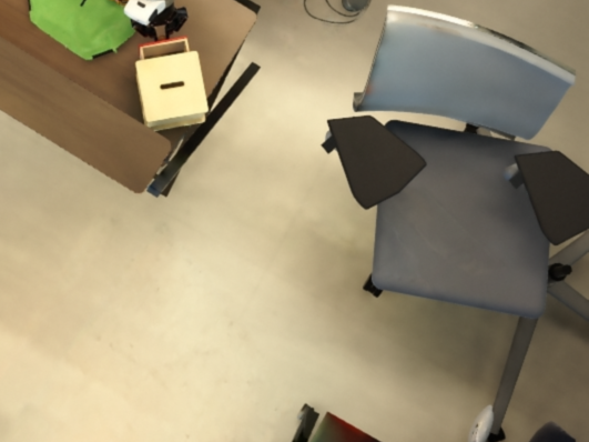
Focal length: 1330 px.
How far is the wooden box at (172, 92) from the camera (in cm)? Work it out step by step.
Real span ≈ 22.1 cm
Endpoints: (162, 35), (178, 126)
Span in the image = √((178 - 162)² + (126 - 35)²) = 92 px
Distance = focal length × real span / span in the image = 1330 × 22.1 / 92 = 319.5 cm
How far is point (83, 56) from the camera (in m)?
3.23
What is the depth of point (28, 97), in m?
3.09
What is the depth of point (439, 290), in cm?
336.2
